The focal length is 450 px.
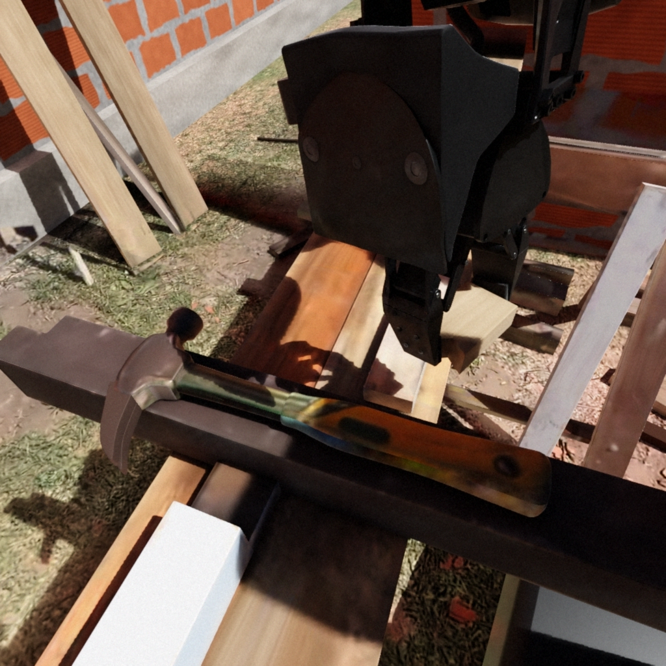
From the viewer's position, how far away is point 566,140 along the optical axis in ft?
2.61

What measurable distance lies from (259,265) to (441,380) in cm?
129.4

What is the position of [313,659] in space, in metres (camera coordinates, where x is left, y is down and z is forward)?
(0.013, 0.218, 0.298)

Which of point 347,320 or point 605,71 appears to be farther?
point 605,71

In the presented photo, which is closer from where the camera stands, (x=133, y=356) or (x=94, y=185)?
(x=133, y=356)

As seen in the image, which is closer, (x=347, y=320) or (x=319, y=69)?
(x=319, y=69)

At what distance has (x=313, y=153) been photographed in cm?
21.3

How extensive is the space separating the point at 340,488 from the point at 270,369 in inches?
6.84

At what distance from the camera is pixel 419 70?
15.3 centimetres

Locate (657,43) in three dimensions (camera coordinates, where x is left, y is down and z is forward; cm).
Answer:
(-81.2, -72.4, 111.6)

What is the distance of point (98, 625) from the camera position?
0.27 m

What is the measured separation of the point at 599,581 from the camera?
0.28 meters

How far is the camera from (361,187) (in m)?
0.20

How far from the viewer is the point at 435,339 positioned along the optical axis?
0.874 ft

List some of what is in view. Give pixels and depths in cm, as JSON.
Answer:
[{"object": "white beam", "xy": [172, 611], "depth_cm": 27.3}, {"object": "leaning pale plank", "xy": [60, 118], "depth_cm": 143.6}]

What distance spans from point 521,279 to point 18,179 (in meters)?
1.83

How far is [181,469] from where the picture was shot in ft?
1.29

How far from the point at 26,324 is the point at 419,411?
1.51m
